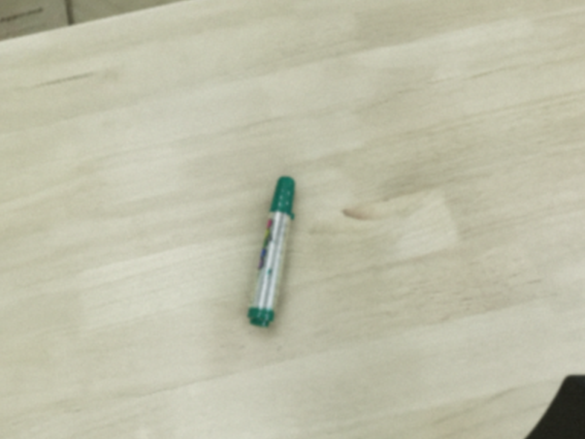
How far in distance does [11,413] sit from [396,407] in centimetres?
27.1

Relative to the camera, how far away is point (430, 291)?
278mm

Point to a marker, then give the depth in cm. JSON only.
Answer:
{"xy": [270, 256], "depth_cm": 26.4}

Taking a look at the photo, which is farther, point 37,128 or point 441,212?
point 37,128

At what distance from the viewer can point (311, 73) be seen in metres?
0.347

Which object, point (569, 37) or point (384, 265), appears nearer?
point (384, 265)

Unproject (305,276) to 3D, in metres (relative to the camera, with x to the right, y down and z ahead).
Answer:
(0.008, 0.044, 0.279)

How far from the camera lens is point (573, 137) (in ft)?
1.072

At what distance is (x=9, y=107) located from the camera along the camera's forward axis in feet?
1.080

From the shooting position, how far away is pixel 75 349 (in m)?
0.255

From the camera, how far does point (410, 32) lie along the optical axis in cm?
36.6

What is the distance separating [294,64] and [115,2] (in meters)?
1.356

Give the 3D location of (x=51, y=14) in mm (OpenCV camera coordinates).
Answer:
(-903, -759, 1281)

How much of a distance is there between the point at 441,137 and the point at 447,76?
66 millimetres

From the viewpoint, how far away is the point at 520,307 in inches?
10.85

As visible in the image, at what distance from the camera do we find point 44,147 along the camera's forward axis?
12.38 inches

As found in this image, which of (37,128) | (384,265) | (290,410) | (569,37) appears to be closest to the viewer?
(290,410)

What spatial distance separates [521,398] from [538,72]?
0.280m
